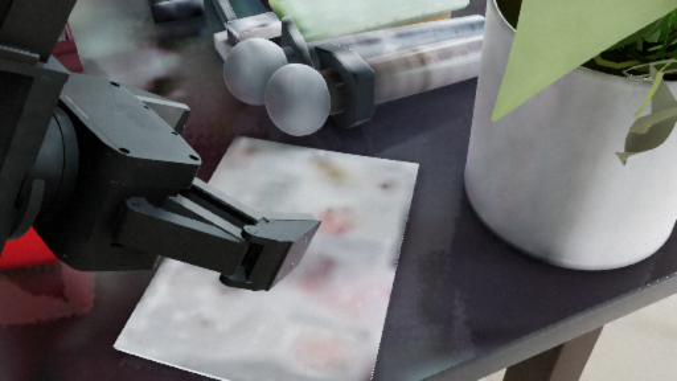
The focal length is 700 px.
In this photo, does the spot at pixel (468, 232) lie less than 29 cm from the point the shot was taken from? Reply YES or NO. NO.
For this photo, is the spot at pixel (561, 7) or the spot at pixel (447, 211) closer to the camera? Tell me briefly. Should be the spot at pixel (561, 7).
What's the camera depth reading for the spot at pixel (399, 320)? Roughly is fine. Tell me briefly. Somewhere near 45 cm.
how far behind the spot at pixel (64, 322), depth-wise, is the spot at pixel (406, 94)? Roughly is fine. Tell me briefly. The spot at pixel (406, 94) sits 14 cm further back.
